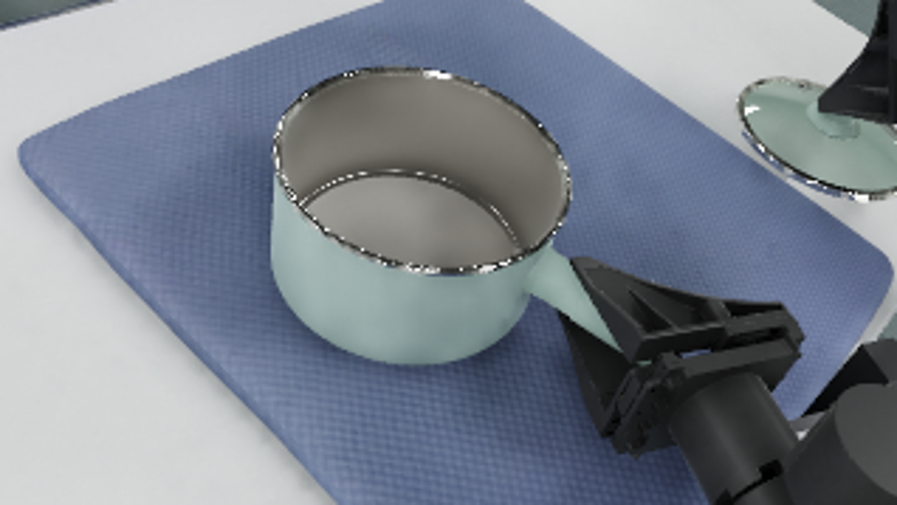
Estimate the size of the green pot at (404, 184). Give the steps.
Real size: about 16.9 cm
Opposite edges: (271, 225), (569, 201)
Apparent size = sqrt((569 - 271)^2 + (225 - 201)^2) = 299 px
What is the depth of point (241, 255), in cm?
51.1
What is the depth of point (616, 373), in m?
0.48
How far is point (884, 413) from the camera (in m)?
0.36
